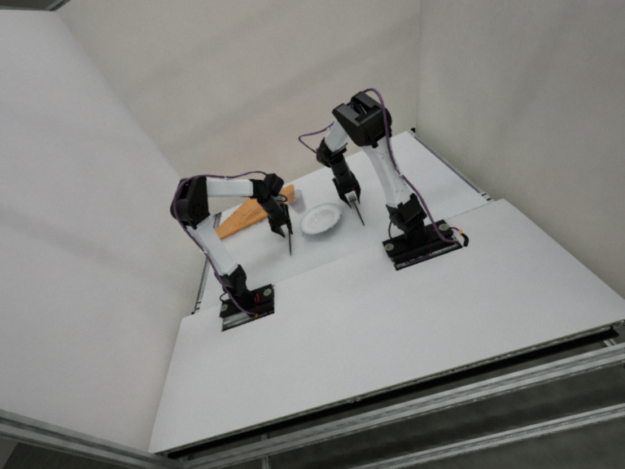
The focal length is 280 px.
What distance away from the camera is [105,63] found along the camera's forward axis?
1.155m

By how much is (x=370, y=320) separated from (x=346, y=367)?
137mm

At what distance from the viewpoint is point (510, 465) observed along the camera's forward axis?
3.253 feet

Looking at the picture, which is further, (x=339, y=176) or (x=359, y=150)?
(x=359, y=150)

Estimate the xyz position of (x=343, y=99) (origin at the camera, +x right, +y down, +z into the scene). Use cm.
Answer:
(14.9, -63.9, 132.6)

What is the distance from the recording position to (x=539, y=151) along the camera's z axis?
69.2 cm

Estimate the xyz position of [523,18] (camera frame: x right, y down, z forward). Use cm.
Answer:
(49.5, -50.7, 65.6)

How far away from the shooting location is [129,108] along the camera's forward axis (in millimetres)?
1267

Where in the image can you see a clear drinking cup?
(299,204)

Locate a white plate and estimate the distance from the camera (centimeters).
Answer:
[309,221], 115.9 centimeters

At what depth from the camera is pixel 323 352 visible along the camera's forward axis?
0.742 meters

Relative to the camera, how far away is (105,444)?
62.9 centimetres

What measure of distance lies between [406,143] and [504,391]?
3.447ft

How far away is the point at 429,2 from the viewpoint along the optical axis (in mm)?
1051

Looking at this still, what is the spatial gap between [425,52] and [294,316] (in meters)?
1.181

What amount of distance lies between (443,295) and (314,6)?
1169mm

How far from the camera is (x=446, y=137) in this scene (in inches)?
45.05

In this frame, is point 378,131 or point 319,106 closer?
point 378,131

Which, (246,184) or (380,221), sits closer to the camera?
(246,184)
